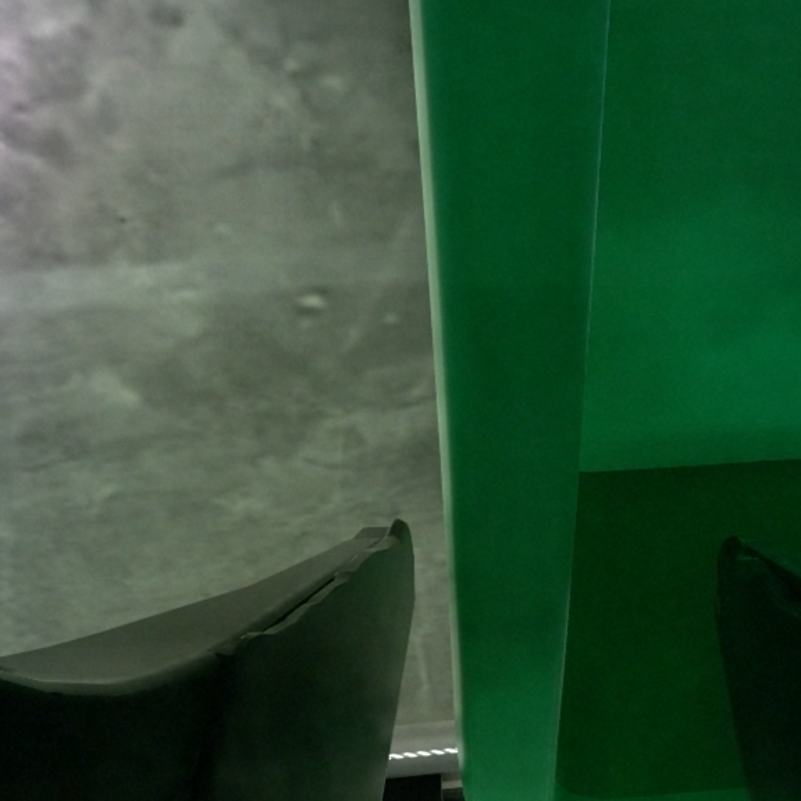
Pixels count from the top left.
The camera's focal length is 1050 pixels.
The left/right gap between the gripper fingers and the surface at column 327, row 541 measures 4.1 centimeters to the left.
Looking down the gripper's axis, the fingertips are behind the surface at column 327, row 541 by 3.6 centimeters.
In the pointing direction, the distance still to close between the jaws and the surface at column 149, row 56 is 3.4 centimeters.
Lining my fingers up with the surface at column 149, row 56 takes a sideways move of 4.9 centimeters to the left.
